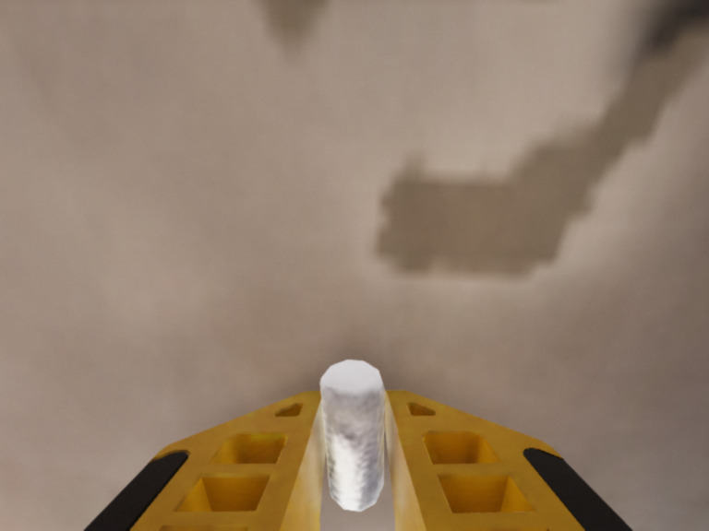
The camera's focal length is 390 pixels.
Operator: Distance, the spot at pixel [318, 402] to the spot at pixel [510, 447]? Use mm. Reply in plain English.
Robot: approx 40 mm
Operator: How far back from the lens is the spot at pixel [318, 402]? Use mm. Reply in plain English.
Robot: Looks like 85 mm.
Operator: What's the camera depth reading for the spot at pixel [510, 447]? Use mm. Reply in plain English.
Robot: Its depth is about 66 mm.
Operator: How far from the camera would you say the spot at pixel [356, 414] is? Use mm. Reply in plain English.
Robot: Somewhere near 77 mm.
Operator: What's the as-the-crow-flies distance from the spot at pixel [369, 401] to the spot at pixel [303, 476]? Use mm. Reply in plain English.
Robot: Around 19 mm.
